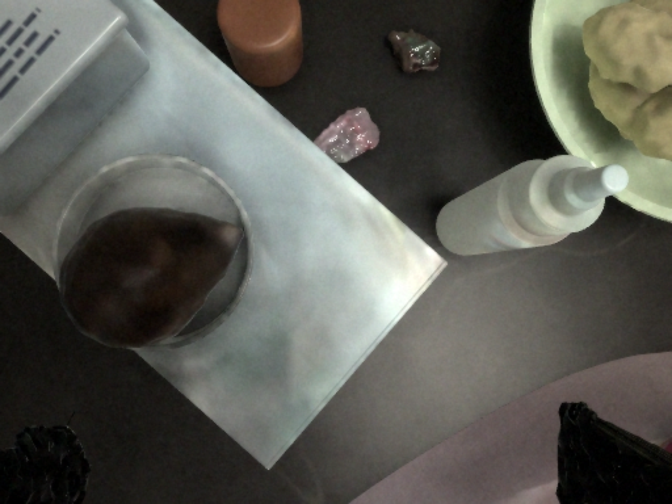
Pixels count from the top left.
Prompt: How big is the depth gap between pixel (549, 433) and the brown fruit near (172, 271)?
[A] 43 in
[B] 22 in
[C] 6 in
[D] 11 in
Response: C

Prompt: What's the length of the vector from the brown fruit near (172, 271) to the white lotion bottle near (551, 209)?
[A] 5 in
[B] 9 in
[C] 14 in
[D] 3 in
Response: A

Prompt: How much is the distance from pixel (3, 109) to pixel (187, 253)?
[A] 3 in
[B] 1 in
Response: A

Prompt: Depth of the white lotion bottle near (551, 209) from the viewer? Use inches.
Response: 7 in

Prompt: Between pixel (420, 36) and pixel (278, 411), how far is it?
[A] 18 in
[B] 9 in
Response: B

